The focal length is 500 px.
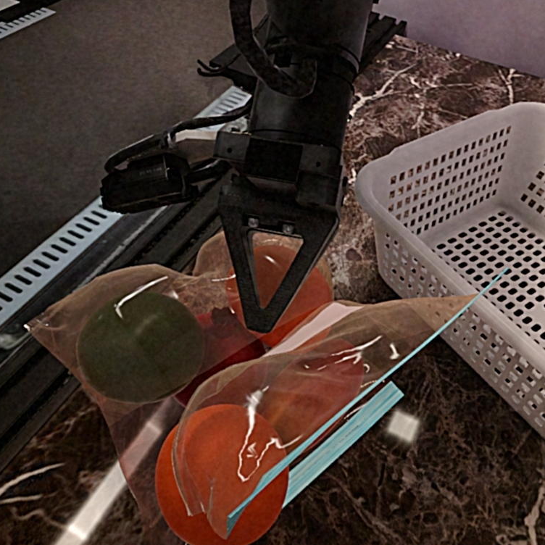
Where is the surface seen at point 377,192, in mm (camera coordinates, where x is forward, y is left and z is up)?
(423, -89, 68)

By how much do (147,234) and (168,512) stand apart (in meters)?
0.292

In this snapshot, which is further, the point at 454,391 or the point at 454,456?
the point at 454,391

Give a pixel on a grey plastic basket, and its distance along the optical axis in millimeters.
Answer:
[530,138], 507 millimeters

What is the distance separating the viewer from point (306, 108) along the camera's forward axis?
0.879ft

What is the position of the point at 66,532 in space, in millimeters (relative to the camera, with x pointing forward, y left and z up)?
(319, 131, -165)

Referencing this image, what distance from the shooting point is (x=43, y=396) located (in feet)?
1.262

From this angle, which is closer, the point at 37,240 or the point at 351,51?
the point at 351,51

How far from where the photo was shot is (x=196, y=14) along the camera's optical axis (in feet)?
2.661

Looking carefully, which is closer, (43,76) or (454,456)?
(454,456)

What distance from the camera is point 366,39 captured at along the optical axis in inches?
29.60

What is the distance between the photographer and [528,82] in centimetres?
75.0

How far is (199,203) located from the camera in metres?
0.527

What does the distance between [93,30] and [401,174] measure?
1.690 ft

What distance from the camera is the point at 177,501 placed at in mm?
253

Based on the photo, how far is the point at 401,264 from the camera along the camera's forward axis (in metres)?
0.411

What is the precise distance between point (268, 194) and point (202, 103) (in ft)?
1.369

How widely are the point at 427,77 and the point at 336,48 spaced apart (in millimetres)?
531
